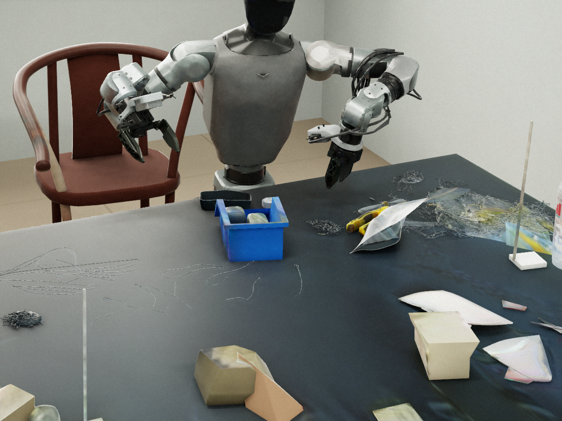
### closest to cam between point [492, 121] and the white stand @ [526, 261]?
the white stand @ [526, 261]

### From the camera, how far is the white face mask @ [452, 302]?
8.3 feet

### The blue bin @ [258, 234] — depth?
9.0 feet

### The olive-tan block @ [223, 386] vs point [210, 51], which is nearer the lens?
the olive-tan block @ [223, 386]

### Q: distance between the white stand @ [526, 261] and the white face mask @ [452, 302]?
0.9 feet

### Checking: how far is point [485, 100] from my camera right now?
15.5 feet

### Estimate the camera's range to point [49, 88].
13.1 feet

